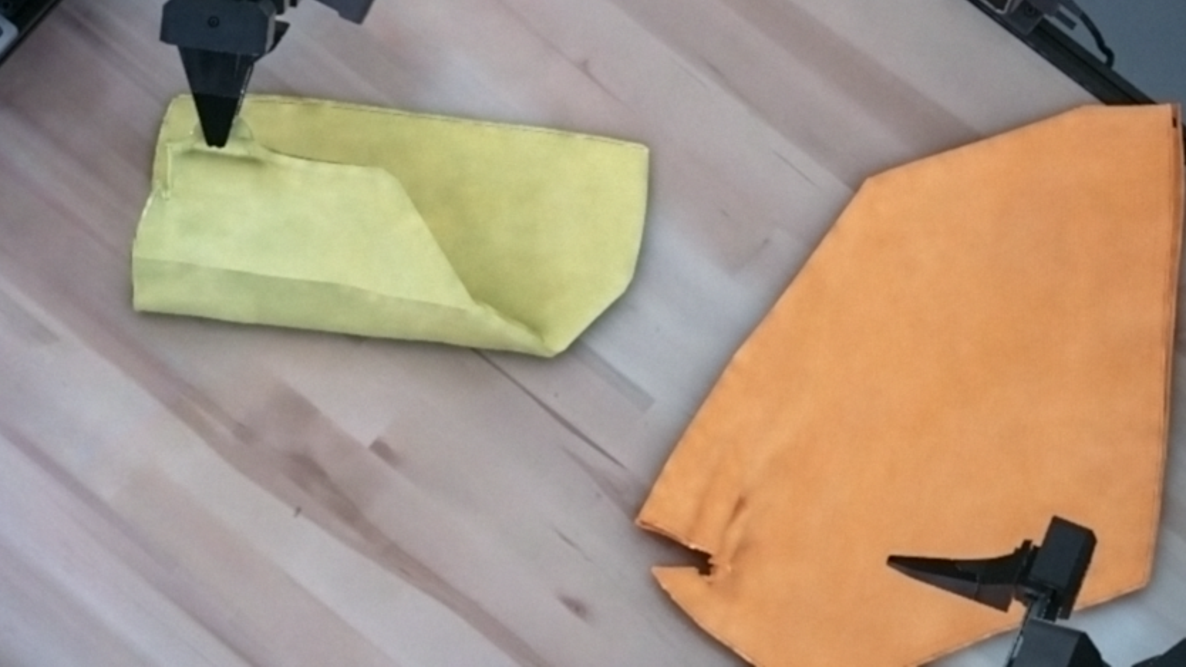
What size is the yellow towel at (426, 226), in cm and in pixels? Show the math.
Real size ≈ 29.5 cm
Edge pixels: (149, 196), (638, 250)
Size in the image = sqrt((638 - 149)^2 + (250 - 196)^2) = 492 px
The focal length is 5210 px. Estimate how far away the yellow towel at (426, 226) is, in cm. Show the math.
Depth = focal length * real size / size in the image = 5210 * 29.5 / 492 = 312.4 cm
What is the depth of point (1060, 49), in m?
3.122
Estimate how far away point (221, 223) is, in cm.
296.6
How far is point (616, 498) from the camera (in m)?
3.020
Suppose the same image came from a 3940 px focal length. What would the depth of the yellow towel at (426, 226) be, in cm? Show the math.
Depth = focal length * real size / size in the image = 3940 * 29.5 / 492 = 236.2 cm
